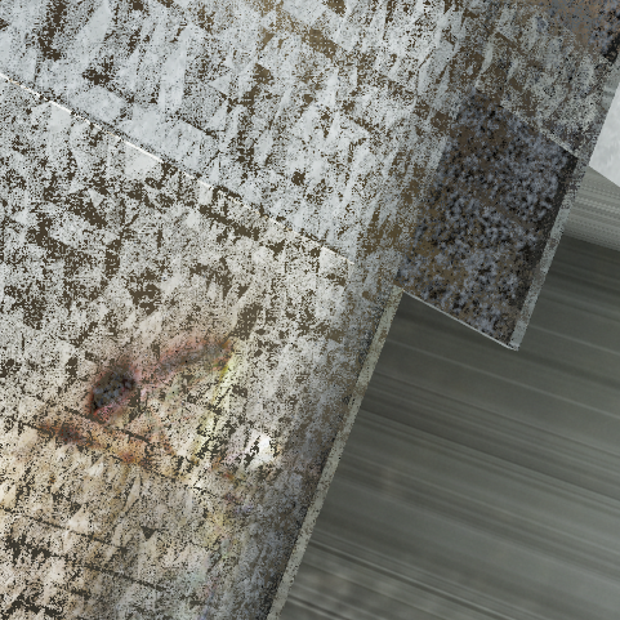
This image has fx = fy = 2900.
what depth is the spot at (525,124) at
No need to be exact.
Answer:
2.2 metres
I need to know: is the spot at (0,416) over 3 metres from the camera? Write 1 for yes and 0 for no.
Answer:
0
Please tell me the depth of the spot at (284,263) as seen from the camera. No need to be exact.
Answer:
2.0 metres
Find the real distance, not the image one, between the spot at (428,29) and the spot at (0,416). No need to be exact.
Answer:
0.5 metres
